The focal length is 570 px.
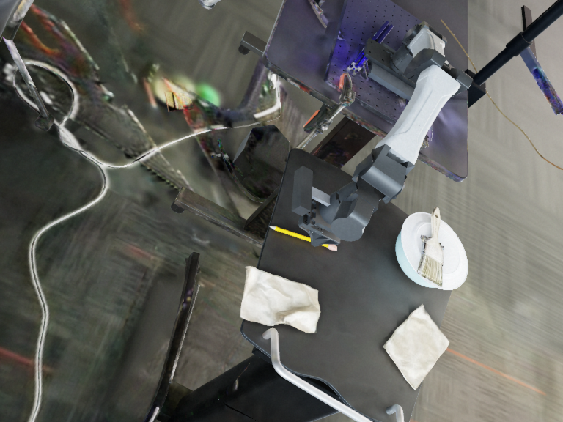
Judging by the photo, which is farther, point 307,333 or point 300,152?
point 300,152

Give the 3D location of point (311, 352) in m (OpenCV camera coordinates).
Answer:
(0.058, 0.269, 1.077)

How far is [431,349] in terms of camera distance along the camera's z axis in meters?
1.221

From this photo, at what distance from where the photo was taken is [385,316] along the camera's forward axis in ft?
3.963

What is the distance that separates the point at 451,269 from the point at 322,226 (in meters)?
0.364

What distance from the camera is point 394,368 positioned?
1.155 m

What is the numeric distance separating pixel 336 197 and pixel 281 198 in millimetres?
198

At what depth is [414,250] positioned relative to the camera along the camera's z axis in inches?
48.73

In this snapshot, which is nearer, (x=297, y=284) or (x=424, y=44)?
(x=297, y=284)

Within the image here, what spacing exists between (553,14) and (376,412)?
106.4 centimetres

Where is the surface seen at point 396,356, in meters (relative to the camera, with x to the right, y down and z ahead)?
(0.238, 0.300, 1.168)

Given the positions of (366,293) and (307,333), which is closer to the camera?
(307,333)

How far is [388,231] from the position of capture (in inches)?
52.81

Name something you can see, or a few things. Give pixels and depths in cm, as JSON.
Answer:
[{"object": "beige cloth", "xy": [413, 362], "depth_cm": 117.8}, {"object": "paintbrush", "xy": [435, 260], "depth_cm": 122.9}]

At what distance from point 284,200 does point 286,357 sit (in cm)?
34.5

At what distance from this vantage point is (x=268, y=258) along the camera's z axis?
1.132 metres

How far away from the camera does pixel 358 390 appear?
1.086m

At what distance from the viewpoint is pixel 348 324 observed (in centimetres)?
115.0
